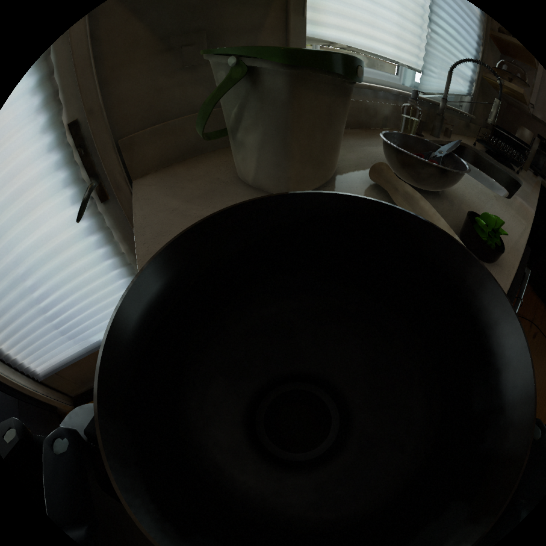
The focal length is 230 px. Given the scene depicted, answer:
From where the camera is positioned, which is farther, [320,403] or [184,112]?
[184,112]

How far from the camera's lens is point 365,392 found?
0.119m

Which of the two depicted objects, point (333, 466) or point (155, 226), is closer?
point (333, 466)

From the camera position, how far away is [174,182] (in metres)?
0.408

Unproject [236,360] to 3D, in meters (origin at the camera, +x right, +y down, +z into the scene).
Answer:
(-0.017, 0.040, 0.100)

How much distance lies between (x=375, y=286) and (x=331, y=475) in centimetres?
11.3

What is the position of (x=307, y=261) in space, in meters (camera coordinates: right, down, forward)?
(0.010, -0.003, 0.065)

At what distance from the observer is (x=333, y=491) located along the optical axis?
58mm

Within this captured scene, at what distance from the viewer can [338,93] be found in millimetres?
226

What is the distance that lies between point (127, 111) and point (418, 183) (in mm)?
608

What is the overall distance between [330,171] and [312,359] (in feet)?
1.014

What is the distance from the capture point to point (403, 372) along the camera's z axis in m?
0.071

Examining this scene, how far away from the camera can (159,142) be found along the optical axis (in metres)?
0.420

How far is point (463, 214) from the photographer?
32.2cm

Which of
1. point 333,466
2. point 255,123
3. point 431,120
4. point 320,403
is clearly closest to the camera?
point 333,466

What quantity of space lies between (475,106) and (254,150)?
177.4cm

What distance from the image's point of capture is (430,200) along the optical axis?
34.6 cm
